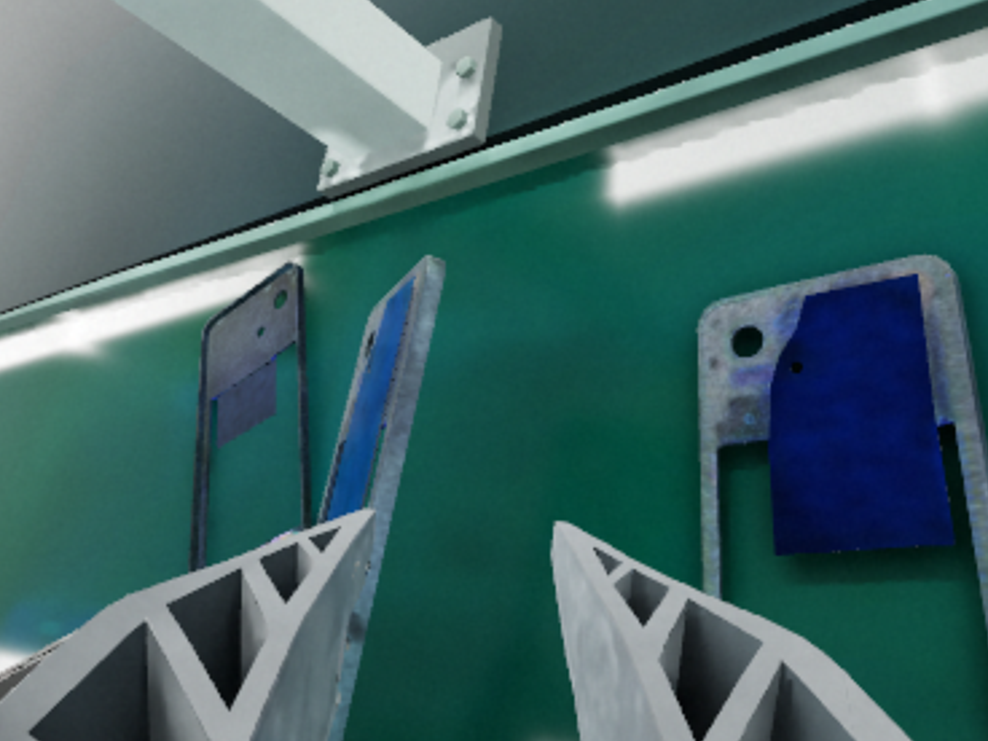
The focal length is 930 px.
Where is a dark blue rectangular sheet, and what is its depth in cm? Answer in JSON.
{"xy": [879, 409], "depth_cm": 25.0}
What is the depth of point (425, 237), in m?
0.425
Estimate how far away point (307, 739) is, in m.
0.080
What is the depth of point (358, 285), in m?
0.442
